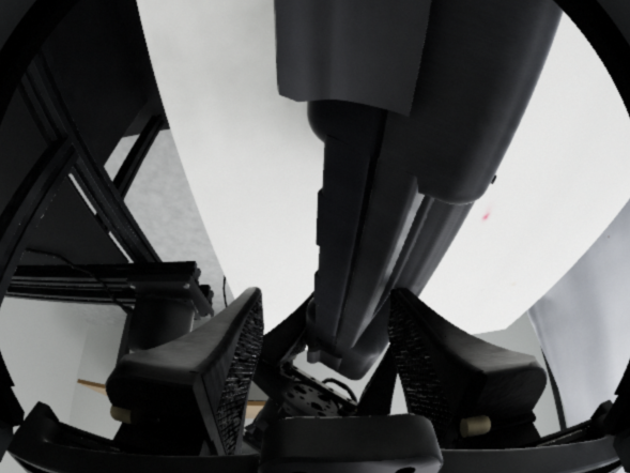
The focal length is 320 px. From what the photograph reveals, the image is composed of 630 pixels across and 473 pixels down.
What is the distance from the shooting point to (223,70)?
223 millimetres

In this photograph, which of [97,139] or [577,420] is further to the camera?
[577,420]

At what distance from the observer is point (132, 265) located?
46.1 cm

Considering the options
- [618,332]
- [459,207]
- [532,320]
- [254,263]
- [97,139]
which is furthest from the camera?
[532,320]

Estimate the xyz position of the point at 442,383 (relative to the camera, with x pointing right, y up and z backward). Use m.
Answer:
(0.033, -0.037, -0.071)

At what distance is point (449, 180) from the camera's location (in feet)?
0.220

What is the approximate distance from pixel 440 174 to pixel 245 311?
0.072 metres

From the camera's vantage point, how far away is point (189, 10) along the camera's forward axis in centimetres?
18.0

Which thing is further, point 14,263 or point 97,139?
point 97,139

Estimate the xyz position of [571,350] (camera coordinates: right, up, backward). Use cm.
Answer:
(83.9, -36.9, -76.4)

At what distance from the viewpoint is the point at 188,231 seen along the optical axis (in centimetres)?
153.1

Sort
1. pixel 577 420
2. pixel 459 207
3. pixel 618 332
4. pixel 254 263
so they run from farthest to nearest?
pixel 577 420 > pixel 618 332 > pixel 254 263 > pixel 459 207

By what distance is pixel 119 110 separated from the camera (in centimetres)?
58.6

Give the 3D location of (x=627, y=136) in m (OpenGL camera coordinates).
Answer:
(0.398, 0.128, -0.255)

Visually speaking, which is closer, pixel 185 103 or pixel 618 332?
pixel 185 103

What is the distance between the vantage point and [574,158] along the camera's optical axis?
29.2cm

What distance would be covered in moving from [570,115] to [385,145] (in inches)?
12.88

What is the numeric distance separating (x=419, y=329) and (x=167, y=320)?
0.421 meters

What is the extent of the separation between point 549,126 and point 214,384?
366 millimetres

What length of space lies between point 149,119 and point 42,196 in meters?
0.622

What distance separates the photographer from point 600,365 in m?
0.628

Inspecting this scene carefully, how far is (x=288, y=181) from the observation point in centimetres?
32.1

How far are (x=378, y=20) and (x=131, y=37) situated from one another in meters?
0.819
